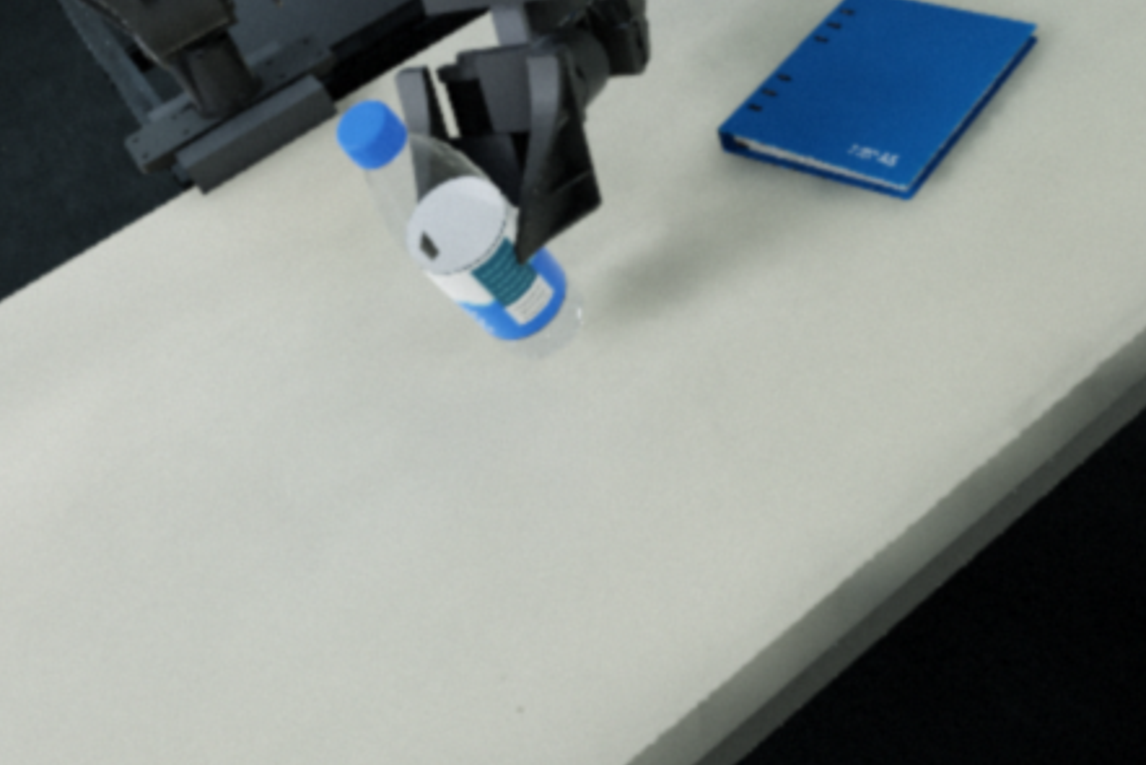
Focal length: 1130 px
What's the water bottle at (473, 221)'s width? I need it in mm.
59 mm
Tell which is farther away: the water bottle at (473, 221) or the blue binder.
The blue binder
